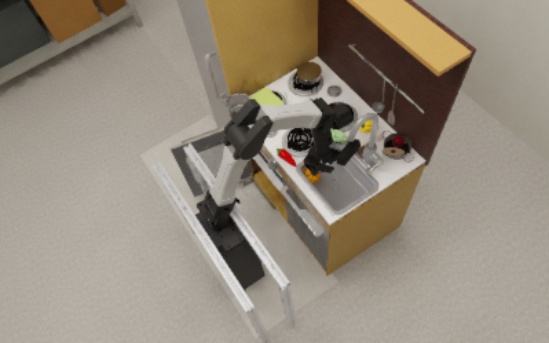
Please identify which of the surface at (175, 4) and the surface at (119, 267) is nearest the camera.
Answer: The surface at (119, 267)
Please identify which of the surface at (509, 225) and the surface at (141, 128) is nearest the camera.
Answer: The surface at (509, 225)
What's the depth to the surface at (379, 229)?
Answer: 5.7ft
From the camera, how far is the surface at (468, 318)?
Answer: 5.6ft
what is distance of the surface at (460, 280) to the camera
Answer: 5.8ft
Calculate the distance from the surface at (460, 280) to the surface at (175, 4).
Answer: 7.1ft
